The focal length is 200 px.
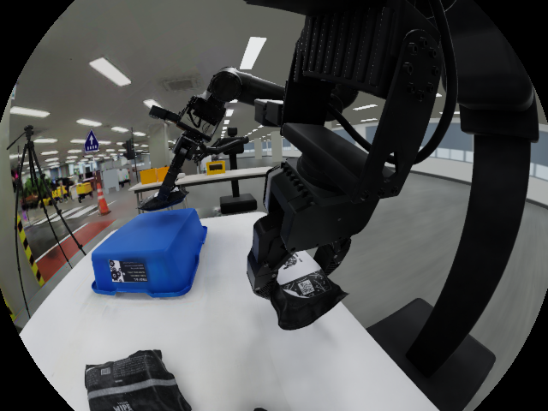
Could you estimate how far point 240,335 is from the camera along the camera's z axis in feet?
0.72

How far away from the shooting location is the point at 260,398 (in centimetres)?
13.1

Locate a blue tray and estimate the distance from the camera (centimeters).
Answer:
(147, 252), 28.1 centimeters

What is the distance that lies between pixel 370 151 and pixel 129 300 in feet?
1.32

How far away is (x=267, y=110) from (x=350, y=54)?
0.11 meters

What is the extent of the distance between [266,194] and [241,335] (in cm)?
19.4

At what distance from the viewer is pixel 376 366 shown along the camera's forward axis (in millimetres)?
149

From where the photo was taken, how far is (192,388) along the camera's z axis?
0.13 meters

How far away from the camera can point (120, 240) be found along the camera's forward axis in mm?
319

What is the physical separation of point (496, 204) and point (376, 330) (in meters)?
0.64

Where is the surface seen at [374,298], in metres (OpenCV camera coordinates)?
(0.708, 0.653, 1.156)

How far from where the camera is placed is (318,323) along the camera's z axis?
23.3 cm

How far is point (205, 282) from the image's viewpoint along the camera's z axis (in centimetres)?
33.0

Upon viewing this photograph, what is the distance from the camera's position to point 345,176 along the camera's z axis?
0.09 m

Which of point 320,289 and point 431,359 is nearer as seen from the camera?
point 320,289

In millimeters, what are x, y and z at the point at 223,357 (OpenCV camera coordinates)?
(-61, 183, 182)

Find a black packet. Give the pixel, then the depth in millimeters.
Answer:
(299,274), 217 millimeters

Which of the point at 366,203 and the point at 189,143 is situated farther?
the point at 189,143

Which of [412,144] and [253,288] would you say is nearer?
[412,144]
